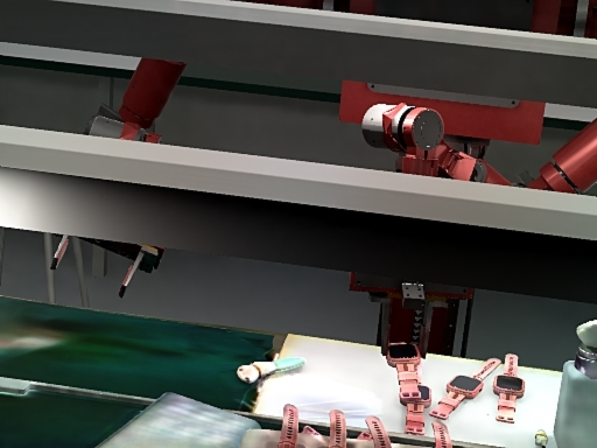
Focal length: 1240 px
**I need to know which of the surface at (506, 188) and the surface at (90, 26) is farther from the camera. Tell me briefly.**
Probably the surface at (90, 26).

**What is the true 3D distance from the pink watch at (458, 384) to the surface at (564, 74) in feet? Tell me briefly.**
~1.6 ft

**How far is the pink watch at (458, 384) from me, looking through this camera in feet? Tell me briefly.**
Approximately 5.8 ft.

**distance the surface at (377, 30) and the surface at (190, 371)
Report lengths in feet. Answer in a sentence.**
It comes to 1.8 ft.

**Next, the distance between the surface at (125, 421) and the surface at (506, 188). Report lengths in feet. Tell me briefly.**
Estimated: 2.8 ft.

**the depth at the surface at (413, 288) in feet? Answer in a sentence.**
The surface at (413, 288) sits about 5.3 ft away.

**Depth estimate for the surface at (190, 371), please. Report lengths in feet. Answer in a sentence.**
The depth is 5.8 ft.

